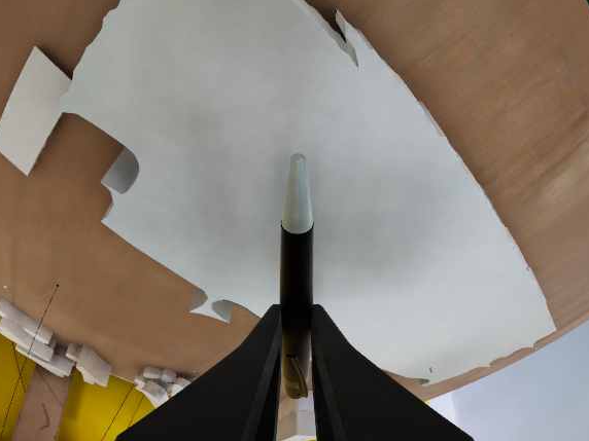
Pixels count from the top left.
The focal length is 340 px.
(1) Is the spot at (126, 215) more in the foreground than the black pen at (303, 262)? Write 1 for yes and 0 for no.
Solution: 0
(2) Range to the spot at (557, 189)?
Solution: 140 millimeters
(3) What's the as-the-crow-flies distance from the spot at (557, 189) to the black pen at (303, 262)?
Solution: 146 millimeters
